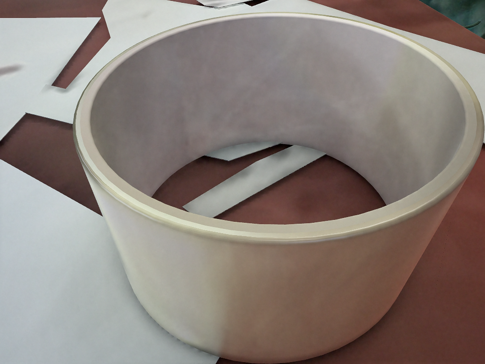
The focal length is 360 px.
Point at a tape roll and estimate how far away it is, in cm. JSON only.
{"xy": [227, 83], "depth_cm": 12.4}
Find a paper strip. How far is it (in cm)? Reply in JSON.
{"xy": [278, 161], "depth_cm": 13.7}
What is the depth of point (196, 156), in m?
0.138
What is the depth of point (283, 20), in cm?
11.1
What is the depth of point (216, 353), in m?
0.088
